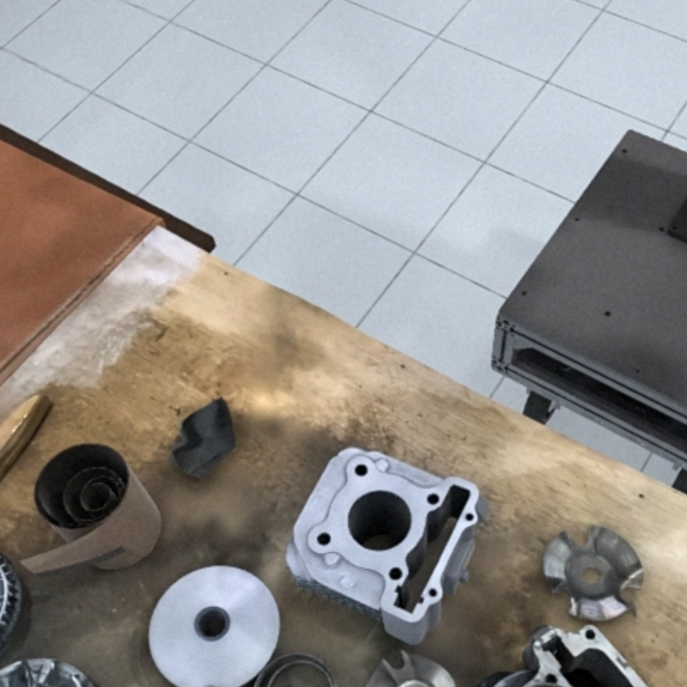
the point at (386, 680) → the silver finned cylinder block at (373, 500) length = 5.8 in
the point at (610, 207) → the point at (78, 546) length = 48.8 in
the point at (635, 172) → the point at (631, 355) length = 16.3 in
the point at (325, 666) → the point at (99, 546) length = 8.2 in
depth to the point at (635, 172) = 65.7 in
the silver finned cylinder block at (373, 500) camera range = 27.8 in
